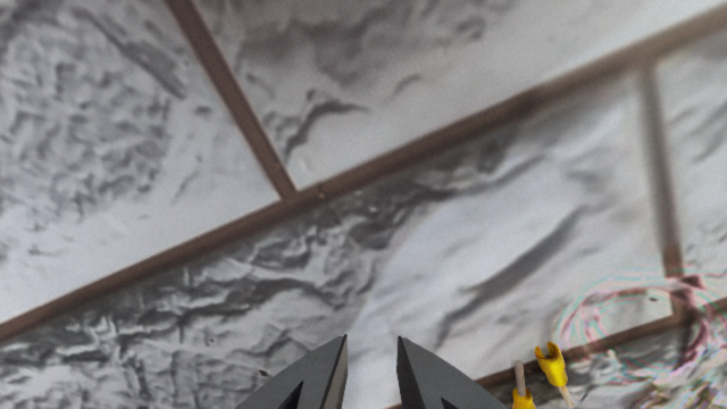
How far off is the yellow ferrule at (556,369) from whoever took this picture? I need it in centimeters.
It's about 11.9 cm away.
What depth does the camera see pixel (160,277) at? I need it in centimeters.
11.2 cm.
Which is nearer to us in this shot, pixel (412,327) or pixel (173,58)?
pixel (173,58)
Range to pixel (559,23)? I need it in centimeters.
Around 8.6 cm.
